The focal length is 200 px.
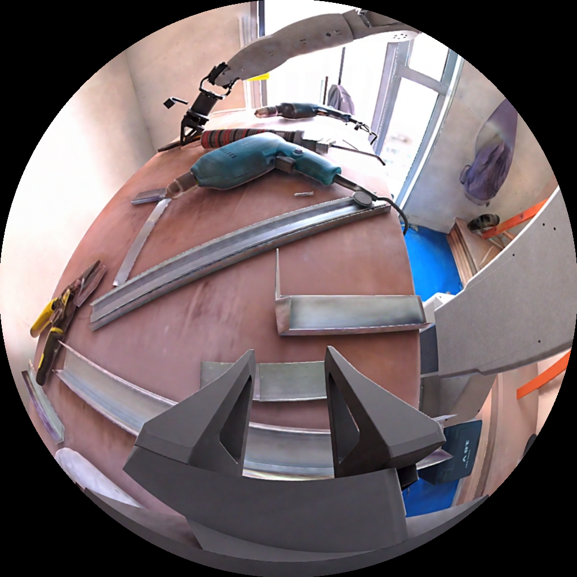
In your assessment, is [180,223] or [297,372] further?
[180,223]

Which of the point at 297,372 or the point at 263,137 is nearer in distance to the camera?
the point at 297,372

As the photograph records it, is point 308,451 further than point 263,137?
No

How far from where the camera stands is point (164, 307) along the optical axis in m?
0.191

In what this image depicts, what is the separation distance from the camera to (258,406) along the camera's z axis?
0.150 meters

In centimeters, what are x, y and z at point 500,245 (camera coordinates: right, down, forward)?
(175.4, -35.7, 95.2)

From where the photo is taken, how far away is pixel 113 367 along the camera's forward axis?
155mm

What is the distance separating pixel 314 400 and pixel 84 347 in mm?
298

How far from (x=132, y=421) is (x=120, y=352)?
80mm

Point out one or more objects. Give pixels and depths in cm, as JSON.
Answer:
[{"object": "silver bracket", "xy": [377, 313], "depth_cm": 18.9}, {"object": "grey metal channel", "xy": [184, 269], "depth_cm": 20.7}, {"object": "steel try square", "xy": [146, 231], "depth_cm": 24.4}, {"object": "teal corded drill", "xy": [224, 163], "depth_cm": 23.5}]

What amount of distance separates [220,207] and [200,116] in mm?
331

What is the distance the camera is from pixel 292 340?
179 mm

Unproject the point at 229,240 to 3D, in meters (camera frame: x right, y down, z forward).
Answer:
(-0.072, -0.059, 0.231)

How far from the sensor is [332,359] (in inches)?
3.56

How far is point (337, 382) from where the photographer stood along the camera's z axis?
0.259 ft

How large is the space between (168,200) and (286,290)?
0.265 metres

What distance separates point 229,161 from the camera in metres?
0.237

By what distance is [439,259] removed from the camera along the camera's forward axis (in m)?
1.121
